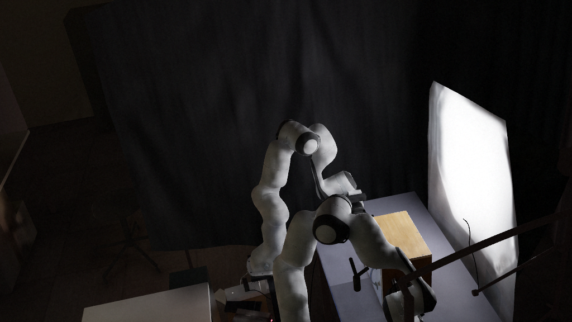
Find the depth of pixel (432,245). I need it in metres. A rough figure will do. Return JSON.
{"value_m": 2.6}

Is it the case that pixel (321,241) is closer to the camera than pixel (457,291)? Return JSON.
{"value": true}

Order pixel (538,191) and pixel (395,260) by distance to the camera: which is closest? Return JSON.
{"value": "pixel (395,260)"}

